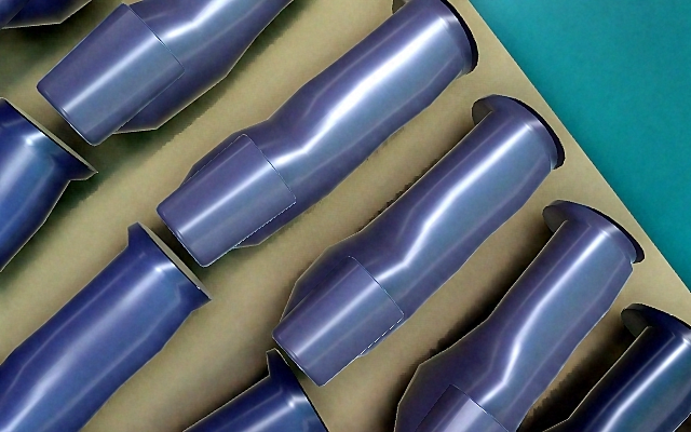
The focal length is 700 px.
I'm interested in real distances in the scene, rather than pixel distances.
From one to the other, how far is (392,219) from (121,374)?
78 mm

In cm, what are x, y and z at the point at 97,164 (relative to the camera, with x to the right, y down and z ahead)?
(-7.0, -1.4, 19.9)

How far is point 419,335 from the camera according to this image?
0.219m

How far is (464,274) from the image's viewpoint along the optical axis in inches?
8.71

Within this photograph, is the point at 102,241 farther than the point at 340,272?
Yes

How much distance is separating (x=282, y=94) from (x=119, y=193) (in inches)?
2.16

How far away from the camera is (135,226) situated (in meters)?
0.179

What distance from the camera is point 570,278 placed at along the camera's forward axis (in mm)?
192

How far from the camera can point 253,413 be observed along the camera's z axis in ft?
0.583

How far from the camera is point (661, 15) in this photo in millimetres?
233

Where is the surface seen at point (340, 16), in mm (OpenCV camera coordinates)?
(-1, -59, 210)

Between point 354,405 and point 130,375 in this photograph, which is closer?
point 130,375

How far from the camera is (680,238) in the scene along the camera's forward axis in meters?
0.239

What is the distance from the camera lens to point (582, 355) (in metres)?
0.231

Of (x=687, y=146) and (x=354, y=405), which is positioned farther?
(x=687, y=146)

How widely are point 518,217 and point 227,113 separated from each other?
0.316 ft

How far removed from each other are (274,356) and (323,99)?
6.9cm
